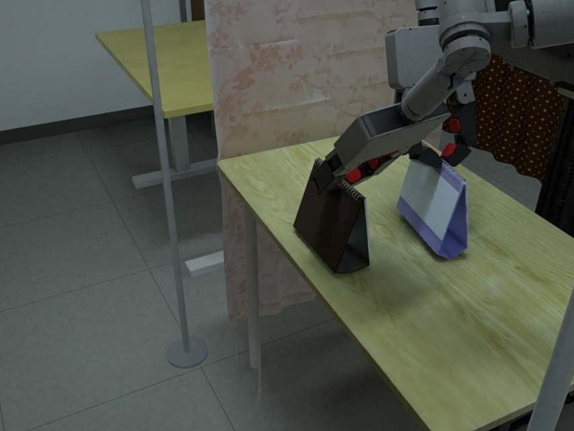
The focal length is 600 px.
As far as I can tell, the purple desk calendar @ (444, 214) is 4 ft from the camera.
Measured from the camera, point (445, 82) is 3 ft away.
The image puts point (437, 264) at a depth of 4 ft.
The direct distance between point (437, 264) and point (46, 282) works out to 6 ft.
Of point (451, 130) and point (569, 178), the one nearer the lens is point (451, 130).
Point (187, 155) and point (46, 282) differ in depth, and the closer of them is point (46, 282).
